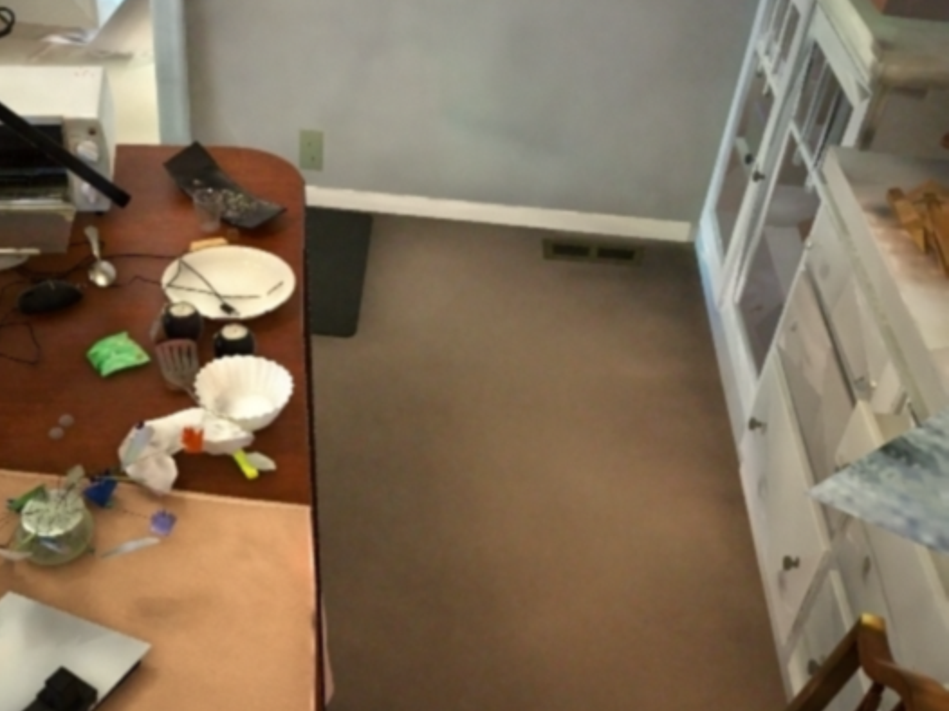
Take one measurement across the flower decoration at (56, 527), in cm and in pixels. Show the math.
Actual size ≈ 9.7 cm
Edge pixels: (34, 489), (74, 557)
Size in the image = √((74 - 34)² + (557 - 489)²) = 79 px
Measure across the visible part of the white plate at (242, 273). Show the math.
Actual size ≈ 21.7 cm
Edge pixels: (162, 283), (294, 283)
Size in the image = 294 - 162 = 132 px
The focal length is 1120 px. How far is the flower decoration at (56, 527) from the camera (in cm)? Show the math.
Depth = focal length · actual size / size in the image = 1120 · 9.7 / 79 = 137.5 cm
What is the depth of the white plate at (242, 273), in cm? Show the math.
Depth = focal length · actual size / size in the image = 1120 · 21.7 / 132 = 184.1 cm
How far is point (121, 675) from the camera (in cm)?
124.2
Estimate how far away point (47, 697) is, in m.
1.19
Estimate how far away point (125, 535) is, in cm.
144.1
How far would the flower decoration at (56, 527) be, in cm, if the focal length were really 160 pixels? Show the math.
Depth = focal length · actual size / size in the image = 160 · 9.7 / 79 = 19.6 cm
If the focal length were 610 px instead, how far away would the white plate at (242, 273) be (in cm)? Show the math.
Depth = focal length · actual size / size in the image = 610 · 21.7 / 132 = 100.3 cm
